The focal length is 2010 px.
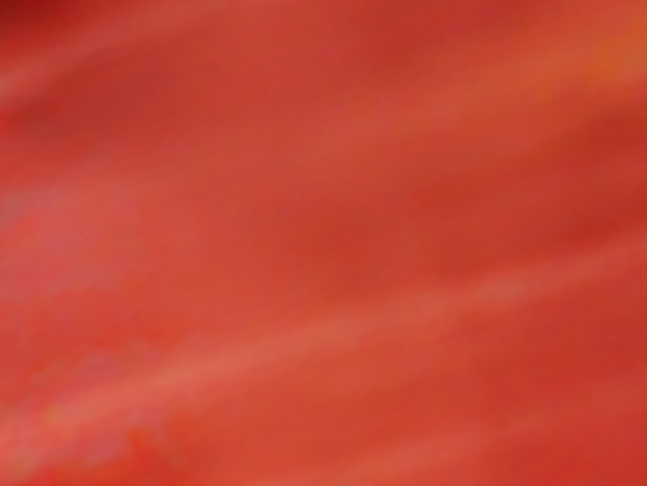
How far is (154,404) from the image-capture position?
21.6cm

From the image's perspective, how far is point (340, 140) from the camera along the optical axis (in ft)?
0.72

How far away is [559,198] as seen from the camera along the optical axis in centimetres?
22.0

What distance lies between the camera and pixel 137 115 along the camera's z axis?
0.724 feet

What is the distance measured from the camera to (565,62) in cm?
22.2

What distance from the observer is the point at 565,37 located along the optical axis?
0.22 meters

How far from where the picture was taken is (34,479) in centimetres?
21.5

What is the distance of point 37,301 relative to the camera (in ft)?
0.71
